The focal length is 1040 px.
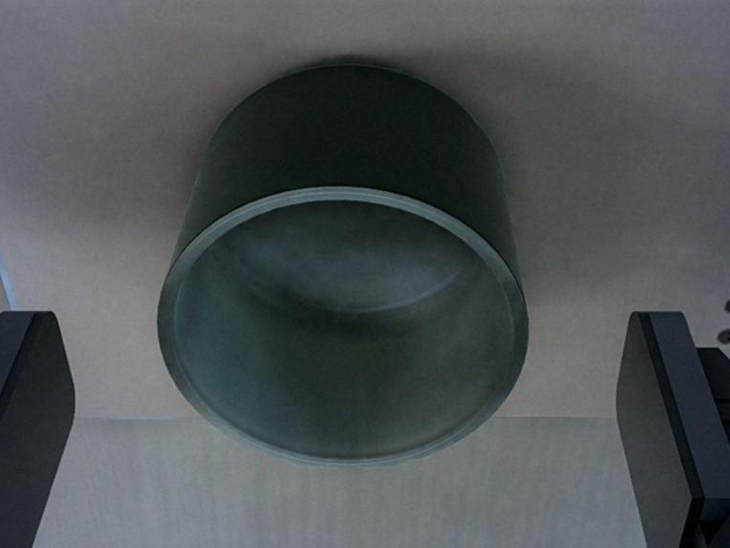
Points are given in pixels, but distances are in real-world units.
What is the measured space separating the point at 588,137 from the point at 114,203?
87 mm

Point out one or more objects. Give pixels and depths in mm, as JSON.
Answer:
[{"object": "small cup", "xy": [308, 250], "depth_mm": 191}]

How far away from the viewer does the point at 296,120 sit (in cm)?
15.9

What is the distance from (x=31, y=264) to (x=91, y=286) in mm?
12

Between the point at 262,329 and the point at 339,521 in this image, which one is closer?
the point at 262,329

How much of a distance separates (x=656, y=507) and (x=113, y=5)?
0.11 metres

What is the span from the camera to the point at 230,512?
264 mm

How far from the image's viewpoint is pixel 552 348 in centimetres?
21.2

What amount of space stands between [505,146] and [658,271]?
0.04 m

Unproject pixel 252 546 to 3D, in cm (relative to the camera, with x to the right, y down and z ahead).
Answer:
(-2.9, 7.1, 27.2)

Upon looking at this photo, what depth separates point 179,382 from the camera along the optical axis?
16.4 cm

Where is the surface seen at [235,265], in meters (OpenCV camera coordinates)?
(-0.024, -0.001, 0.192)

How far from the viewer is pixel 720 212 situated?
191 millimetres

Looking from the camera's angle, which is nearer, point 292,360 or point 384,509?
point 292,360

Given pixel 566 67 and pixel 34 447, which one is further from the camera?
pixel 566 67

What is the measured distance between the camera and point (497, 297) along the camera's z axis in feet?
0.57

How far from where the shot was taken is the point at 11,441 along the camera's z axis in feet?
0.45

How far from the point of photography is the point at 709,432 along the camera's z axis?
0.427 feet
